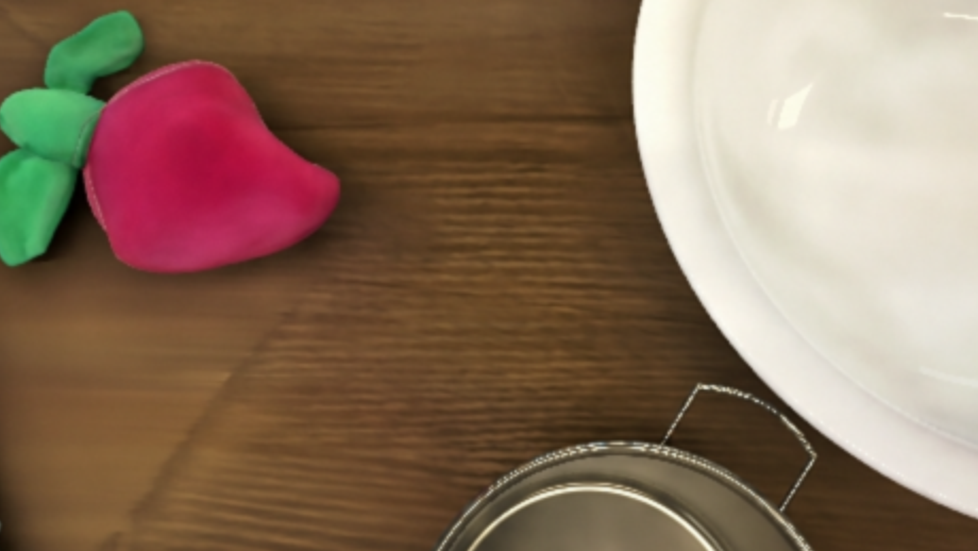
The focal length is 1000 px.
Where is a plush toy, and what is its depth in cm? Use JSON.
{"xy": [192, 167], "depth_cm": 27.0}
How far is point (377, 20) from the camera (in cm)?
32.7
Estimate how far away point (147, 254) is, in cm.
27.4
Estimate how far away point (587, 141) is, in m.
0.313
